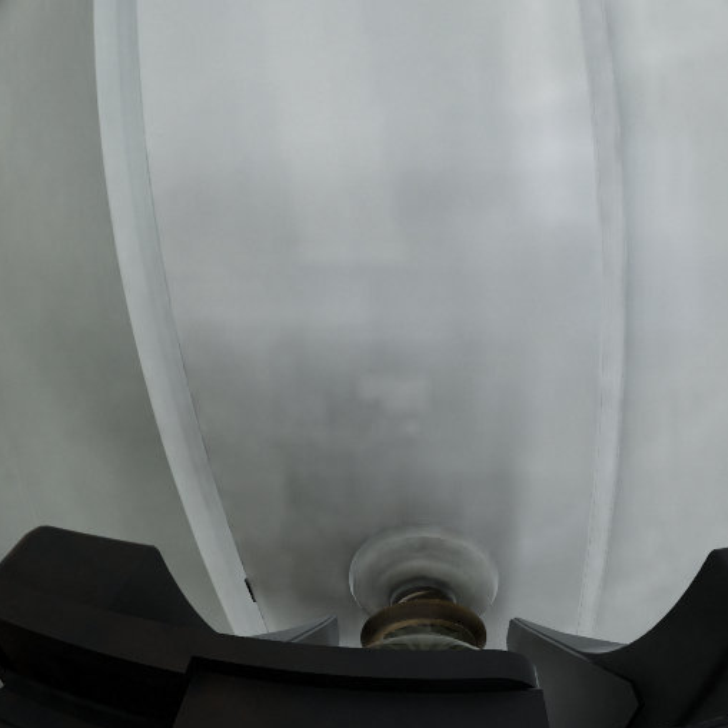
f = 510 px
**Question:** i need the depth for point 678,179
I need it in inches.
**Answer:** 5.0

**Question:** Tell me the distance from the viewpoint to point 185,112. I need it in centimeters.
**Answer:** 12.4

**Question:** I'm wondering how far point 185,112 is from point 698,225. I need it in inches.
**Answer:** 6.1

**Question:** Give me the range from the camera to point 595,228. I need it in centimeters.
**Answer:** 12.3

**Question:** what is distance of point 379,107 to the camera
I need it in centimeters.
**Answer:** 11.9

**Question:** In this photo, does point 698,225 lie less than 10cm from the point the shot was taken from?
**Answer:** No.

